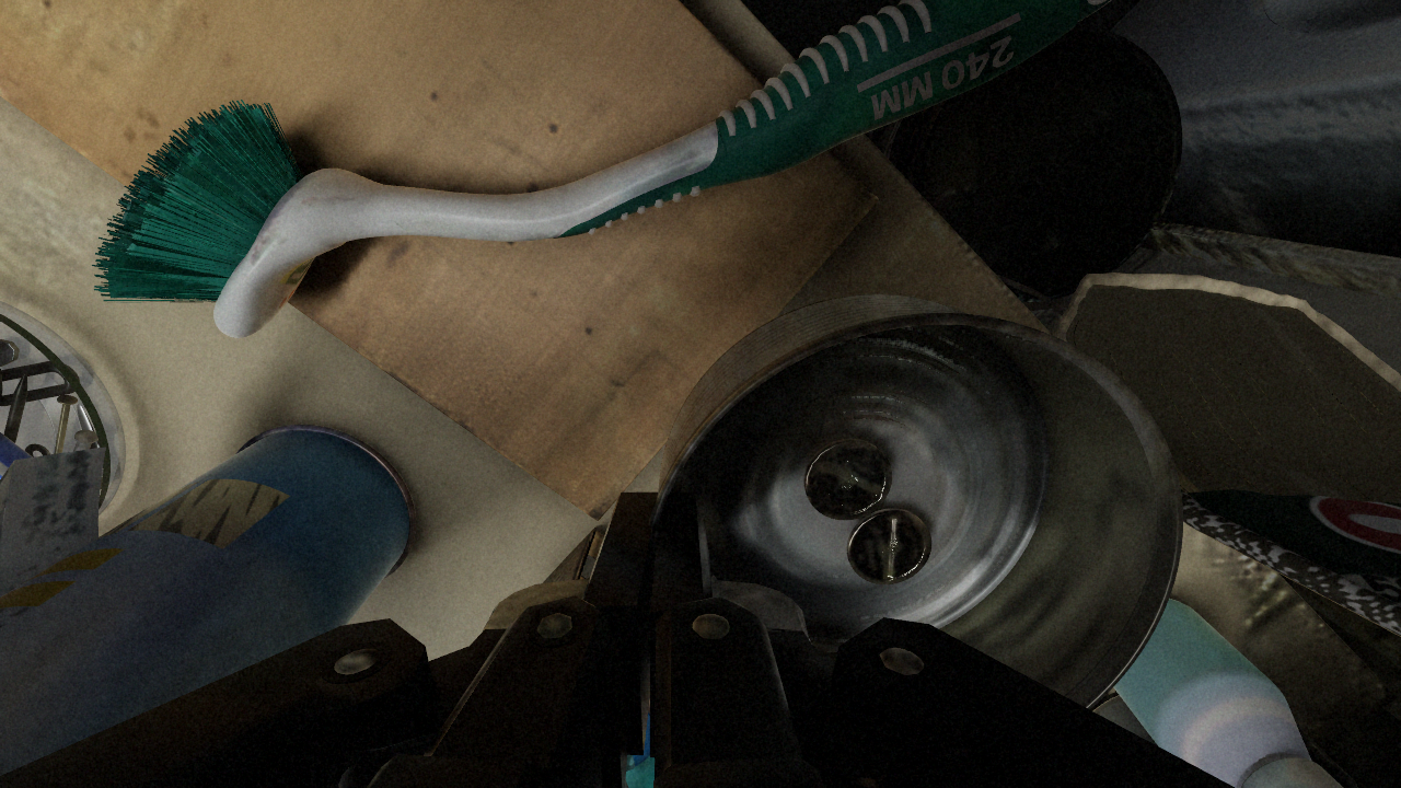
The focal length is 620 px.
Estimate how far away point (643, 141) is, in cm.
17.0
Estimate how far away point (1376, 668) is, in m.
0.307
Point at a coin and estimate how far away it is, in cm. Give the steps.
Position in the image: (829, 486)
Endpoints: (804, 478), (892, 478)
Size in the image = 892 - 804 = 88 px
True size ~ 1.8 cm
Distance from the camera = focal length * true size / size in the image = 620 * 1.8 / 88 = 12.7 cm
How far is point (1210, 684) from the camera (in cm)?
19.7
